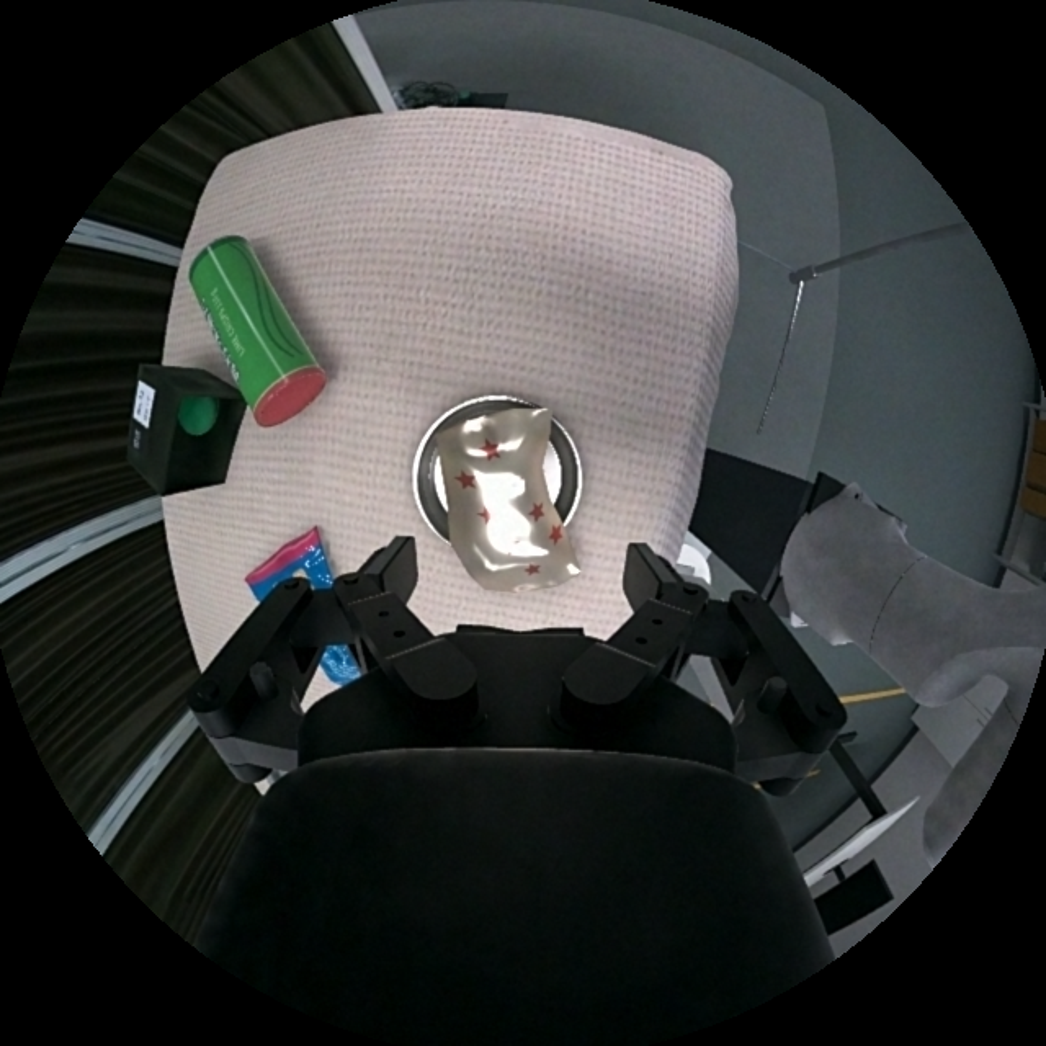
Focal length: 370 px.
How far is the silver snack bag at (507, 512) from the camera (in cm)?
30.5
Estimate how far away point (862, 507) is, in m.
0.270
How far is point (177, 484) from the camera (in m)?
0.255
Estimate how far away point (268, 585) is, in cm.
32.6
